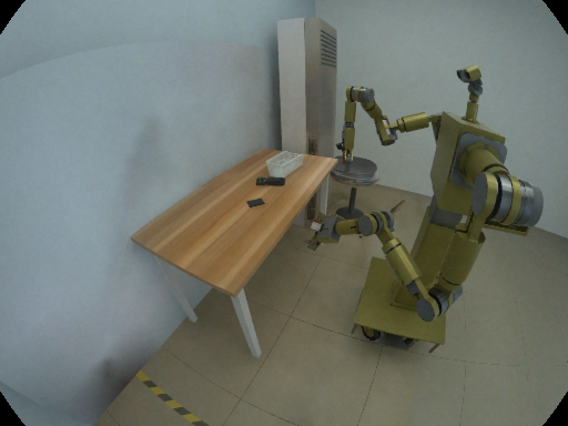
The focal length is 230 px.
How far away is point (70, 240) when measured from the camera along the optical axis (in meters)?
0.60

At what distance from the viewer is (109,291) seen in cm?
79.0

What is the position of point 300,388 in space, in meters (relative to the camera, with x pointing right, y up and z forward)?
(0.083, -0.912, 0.954)

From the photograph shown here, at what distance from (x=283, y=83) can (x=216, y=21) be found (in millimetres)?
684

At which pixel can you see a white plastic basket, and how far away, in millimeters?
(283, 166), 1243 millimeters

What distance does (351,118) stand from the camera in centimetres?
88.3

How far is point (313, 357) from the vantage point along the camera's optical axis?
1.11 m

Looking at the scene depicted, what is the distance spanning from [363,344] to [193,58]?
181.6 centimetres

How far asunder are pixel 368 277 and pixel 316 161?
812mm

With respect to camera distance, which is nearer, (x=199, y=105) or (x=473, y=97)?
(x=473, y=97)

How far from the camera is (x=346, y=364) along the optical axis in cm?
105.4

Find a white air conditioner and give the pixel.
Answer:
(298, 38)

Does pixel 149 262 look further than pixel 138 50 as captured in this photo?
Yes

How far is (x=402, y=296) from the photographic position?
1.01m

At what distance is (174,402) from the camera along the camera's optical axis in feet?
2.76

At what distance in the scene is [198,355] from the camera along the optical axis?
1.10 m

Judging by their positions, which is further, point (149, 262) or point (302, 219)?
point (302, 219)

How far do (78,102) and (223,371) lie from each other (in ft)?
4.65

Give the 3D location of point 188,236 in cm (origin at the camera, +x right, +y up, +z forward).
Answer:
(-38.7, -9.6, 87.5)
